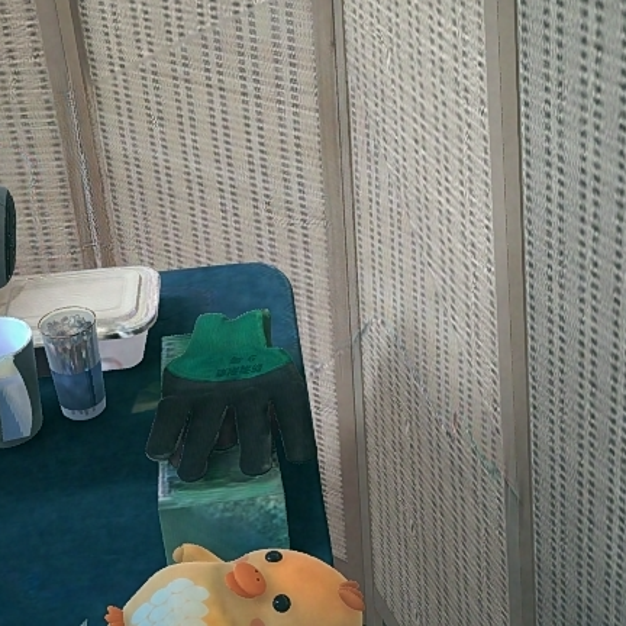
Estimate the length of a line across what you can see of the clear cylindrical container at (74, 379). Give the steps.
True span ≈ 4.4 cm
Opposite edges: (55, 384), (102, 373)
Span in the image = √((102 - 55)² + (384 - 373)²) = 48 px
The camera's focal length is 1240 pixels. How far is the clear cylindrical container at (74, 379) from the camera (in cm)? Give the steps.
Depth = focal length × true span / span in the image = 1240 × 4.4 / 48 = 113.7 cm
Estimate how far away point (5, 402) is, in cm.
106.3
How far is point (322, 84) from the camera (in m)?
1.523
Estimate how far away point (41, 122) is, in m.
1.857
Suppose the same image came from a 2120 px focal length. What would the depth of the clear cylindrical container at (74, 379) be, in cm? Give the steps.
Depth = focal length × true span / span in the image = 2120 × 4.4 / 48 = 194.3 cm
